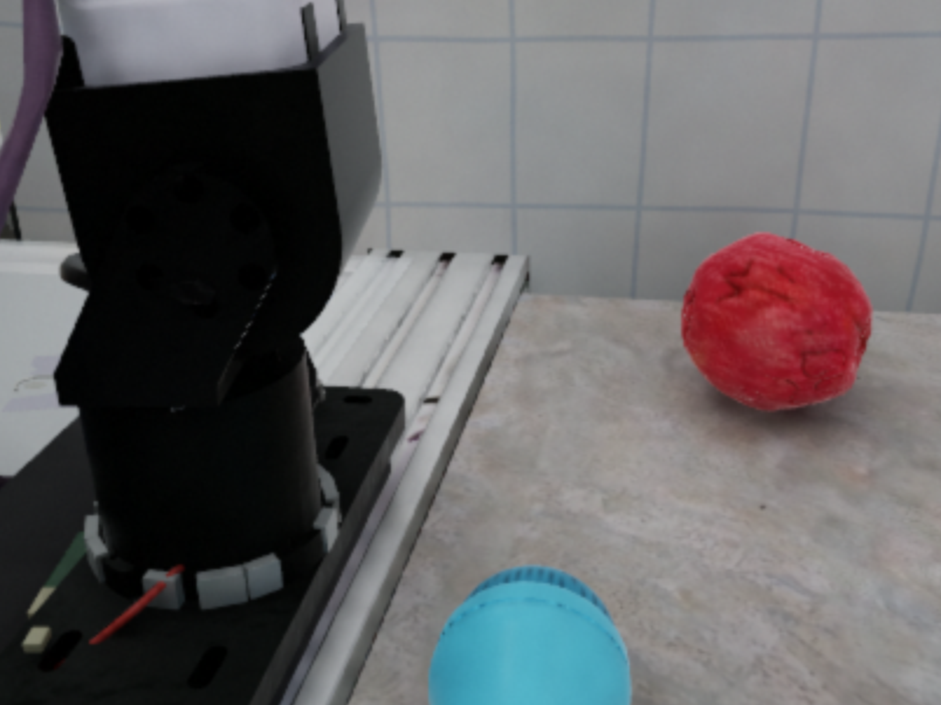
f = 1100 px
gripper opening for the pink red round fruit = 7.0 cm
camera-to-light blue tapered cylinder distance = 23.9 cm
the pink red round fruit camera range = 39.2 cm
